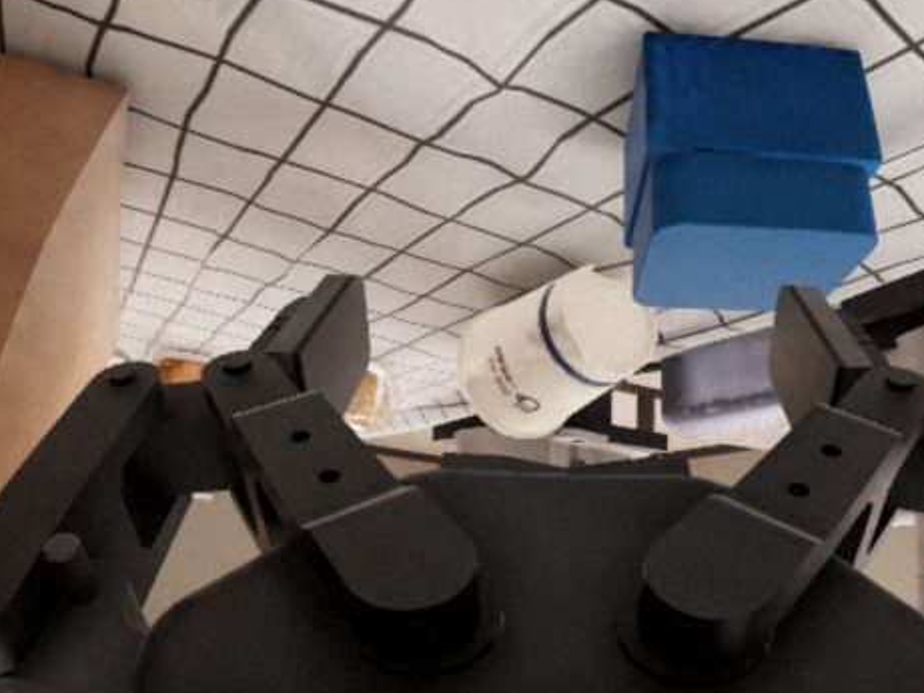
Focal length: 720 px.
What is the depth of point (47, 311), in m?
0.218
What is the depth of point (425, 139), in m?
0.245
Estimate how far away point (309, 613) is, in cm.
6.2
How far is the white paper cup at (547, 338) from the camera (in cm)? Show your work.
Physical size: about 6.1 cm
Edge pixels: (518, 298), (592, 400)
Apparent size = sqrt((592 - 518)^2 + (400 - 298)^2) = 126 px
Depth = focal length * physical size / apparent size = 720 * 6.1 / 126 = 34.9 cm
